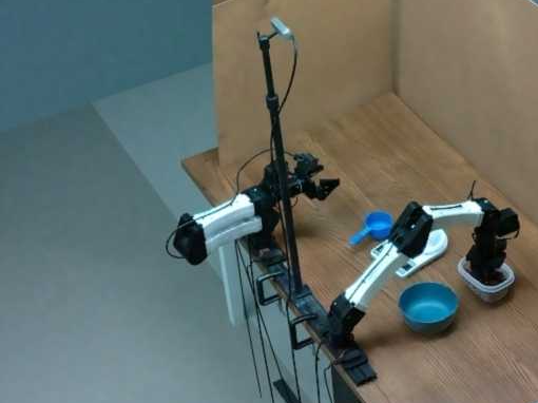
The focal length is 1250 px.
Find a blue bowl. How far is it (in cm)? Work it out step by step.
Location: (428, 309)
Edges: (400, 307), (456, 307)
Size in pixels = 456 − 400 = 56 px
Actual size ≈ 16.1 cm
Distance = focal length × actual size ÷ size in pixels = 1250 × 16.1 ÷ 56 = 359.4 cm
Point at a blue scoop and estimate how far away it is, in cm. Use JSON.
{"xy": [372, 221], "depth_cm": 388.7}
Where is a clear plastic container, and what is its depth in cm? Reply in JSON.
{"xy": [466, 264], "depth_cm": 364.5}
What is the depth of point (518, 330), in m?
3.491
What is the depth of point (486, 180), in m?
4.043
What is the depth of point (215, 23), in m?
3.842
